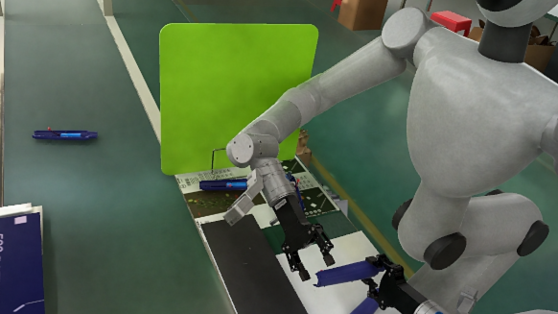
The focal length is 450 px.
- So is the printed sheet at (219, 205) further from the camera than 30 in, would you say?
- yes
- Out of the surface at (138, 195) and the purple shell at (344, 271), which is closer in?
- the purple shell at (344, 271)
- Which sits in front relative to the camera, the surface at (195, 164) or the surface at (267, 287)?
- the surface at (267, 287)
- Depth of the blue shell at (58, 136) from the viewer?
- 51.7 in
